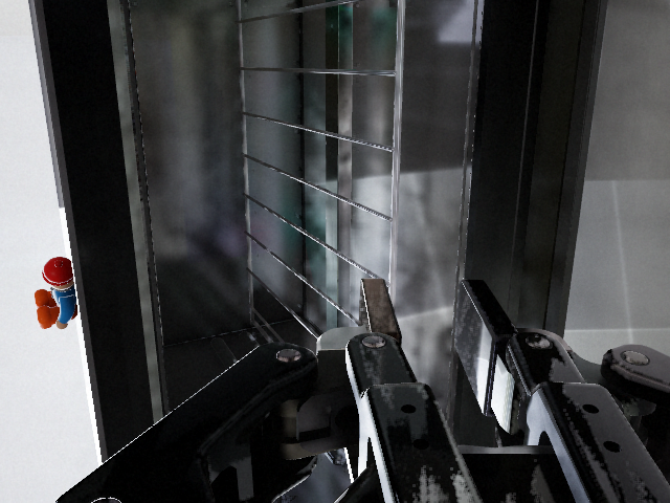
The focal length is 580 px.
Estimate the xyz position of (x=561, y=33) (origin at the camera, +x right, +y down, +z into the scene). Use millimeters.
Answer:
(83, -80, 211)

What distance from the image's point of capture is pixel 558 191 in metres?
0.220

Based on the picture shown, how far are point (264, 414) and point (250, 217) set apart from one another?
1.052 ft

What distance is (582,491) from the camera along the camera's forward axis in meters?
0.080

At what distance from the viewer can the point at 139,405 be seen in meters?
0.210

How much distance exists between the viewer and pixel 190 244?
0.402 metres

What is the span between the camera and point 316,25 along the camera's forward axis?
0.370 meters

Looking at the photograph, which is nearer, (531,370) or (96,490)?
(96,490)

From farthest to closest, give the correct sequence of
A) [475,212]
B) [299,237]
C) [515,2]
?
[299,237] > [475,212] > [515,2]

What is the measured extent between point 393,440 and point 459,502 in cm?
1.5

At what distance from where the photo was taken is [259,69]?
0.341m

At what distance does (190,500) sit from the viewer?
80 mm

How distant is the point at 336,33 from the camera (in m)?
0.309

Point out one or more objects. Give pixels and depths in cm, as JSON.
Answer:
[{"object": "small toy figurine", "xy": [61, 306], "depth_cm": 21.3}, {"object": "oven wire rack", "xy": [394, 219], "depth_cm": 23.3}]

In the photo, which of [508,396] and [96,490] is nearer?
[96,490]

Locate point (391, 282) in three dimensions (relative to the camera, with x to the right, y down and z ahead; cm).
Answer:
(2.3, 1.3, 24.1)

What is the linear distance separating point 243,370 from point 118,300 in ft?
0.336

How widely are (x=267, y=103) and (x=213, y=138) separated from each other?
0.046 metres
